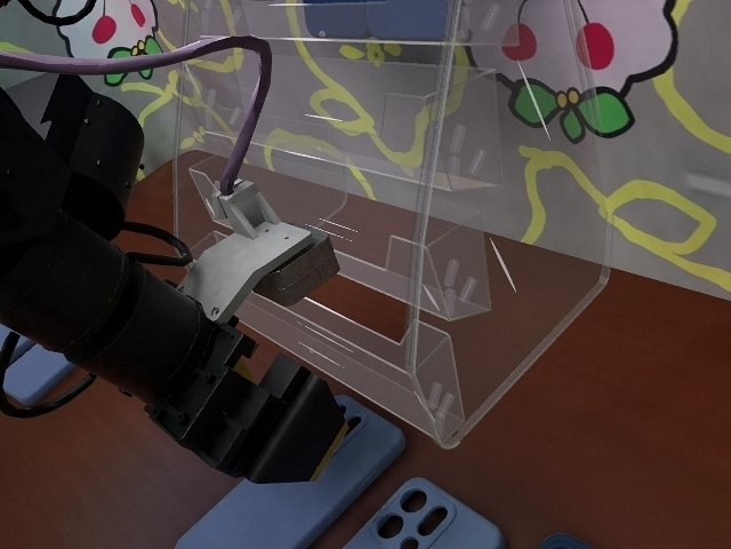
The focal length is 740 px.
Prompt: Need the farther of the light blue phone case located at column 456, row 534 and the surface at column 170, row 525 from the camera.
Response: The surface at column 170, row 525

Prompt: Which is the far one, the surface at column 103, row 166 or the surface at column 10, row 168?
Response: The surface at column 103, row 166

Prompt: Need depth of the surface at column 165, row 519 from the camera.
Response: Roughly 49.7 cm

